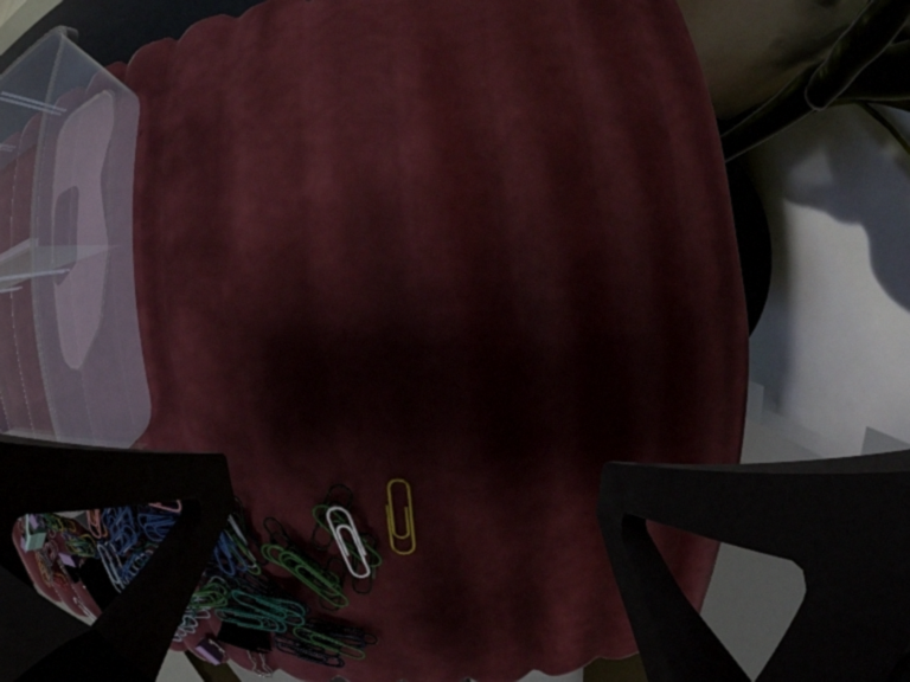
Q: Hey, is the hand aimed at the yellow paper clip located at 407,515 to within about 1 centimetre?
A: no
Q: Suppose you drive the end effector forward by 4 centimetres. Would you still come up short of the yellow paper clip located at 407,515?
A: no
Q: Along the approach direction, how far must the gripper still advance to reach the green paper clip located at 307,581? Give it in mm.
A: 19 millimetres
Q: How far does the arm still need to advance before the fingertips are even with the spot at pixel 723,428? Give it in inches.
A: 1.2 inches
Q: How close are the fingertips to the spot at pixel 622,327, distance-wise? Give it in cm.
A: 7.7 centimetres
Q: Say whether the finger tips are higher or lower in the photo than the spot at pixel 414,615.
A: higher
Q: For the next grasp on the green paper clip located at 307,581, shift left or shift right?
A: left
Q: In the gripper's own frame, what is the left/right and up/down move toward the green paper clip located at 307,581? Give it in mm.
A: 38 millimetres to the left, then 49 millimetres down
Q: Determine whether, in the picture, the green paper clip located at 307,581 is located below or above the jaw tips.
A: below
